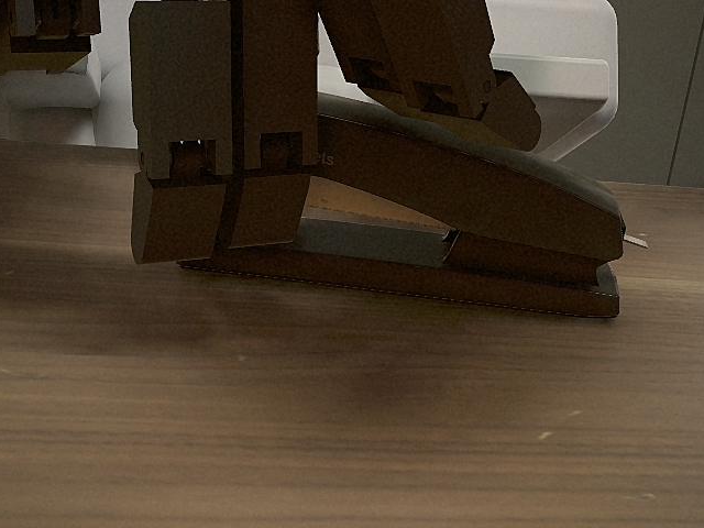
the surface at (256, 180) range from camera	38.2 cm
camera depth of the surface at (525, 407)	36.9 cm
estimated depth of the surface at (409, 191)	41.7 cm
depth of the surface at (358, 102)	42.9 cm
the surface at (535, 384) range from camera	38.3 cm
measured distance the surface at (358, 102) to the surface at (525, 407)	12.6 cm
the surface at (365, 57) camera depth	37.9 cm
the surface at (403, 32) camera distance	35.1 cm
